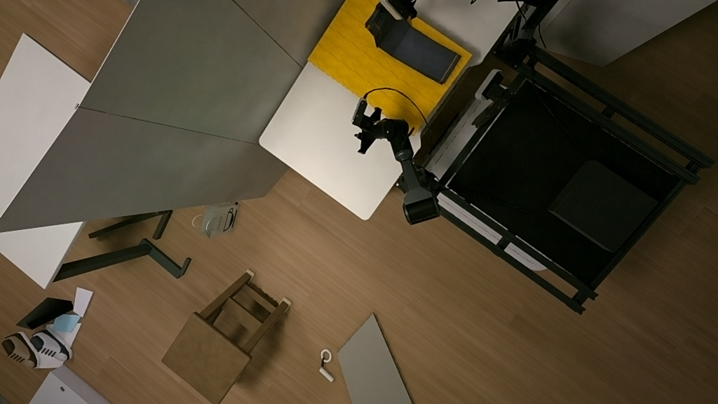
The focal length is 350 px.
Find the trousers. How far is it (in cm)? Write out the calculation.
Position in the image: (430, 52)
Edge pixels: (400, 61), (418, 30)
Size in the image = √((418 − 400)² + (61 − 30)²) = 36 px
Physical size ≈ 12.9 cm
Depth = focal length × physical size ÷ size in the image = 350 × 12.9 ÷ 36 = 125.4 cm
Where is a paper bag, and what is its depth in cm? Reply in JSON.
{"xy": [217, 223], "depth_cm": 209.2}
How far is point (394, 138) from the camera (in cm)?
100.1
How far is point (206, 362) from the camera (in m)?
1.933
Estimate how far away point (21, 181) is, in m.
1.700
